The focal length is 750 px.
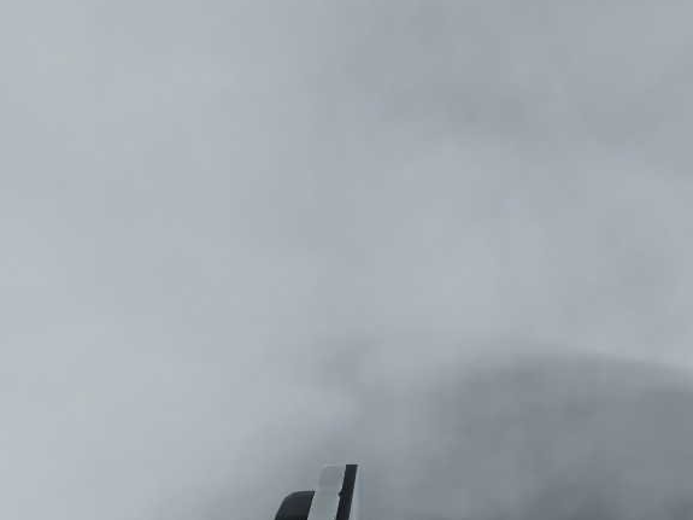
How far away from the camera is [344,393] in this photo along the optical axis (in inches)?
6.52

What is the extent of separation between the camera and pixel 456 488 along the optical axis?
0.168m

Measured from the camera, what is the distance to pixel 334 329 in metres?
0.163

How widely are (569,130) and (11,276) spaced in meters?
0.119

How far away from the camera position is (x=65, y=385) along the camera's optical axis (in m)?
0.170

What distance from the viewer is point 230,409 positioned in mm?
168

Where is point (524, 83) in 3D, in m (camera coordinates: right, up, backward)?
(0.036, 0.035, -0.150)

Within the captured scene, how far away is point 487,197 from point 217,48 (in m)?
0.060

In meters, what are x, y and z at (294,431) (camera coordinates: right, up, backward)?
(-0.011, -0.039, -0.168)

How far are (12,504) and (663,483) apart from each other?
0.150 m

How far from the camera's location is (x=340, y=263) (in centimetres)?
16.0

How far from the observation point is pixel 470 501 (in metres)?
0.169

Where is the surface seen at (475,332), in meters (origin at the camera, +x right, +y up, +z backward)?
(0.028, -0.016, -0.161)

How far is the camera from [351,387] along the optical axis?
0.165m

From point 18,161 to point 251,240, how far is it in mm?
47

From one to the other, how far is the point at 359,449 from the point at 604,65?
9.7 centimetres

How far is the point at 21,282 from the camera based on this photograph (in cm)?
16.6

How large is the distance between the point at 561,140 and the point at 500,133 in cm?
1.2
